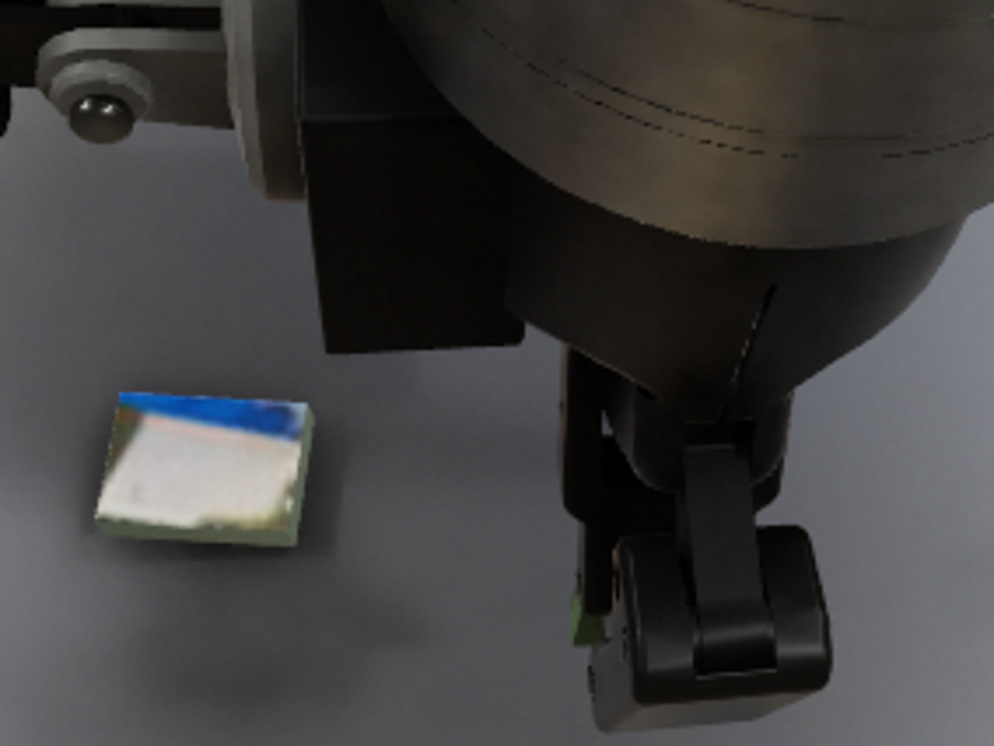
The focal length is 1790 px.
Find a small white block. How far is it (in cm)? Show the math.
Location: (243, 499)
Edge pixels: (105, 463), (303, 475)
Size in pixels = sqrt((303 - 105)^2 + (475 - 463)^2) = 198 px
Physical size: about 5.0 cm
Depth = focal length * physical size / size in pixels = 1790 * 5.0 / 198 = 45.2 cm
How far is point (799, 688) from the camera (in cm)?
23.9
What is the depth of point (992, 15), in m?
0.146
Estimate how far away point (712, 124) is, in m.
0.159
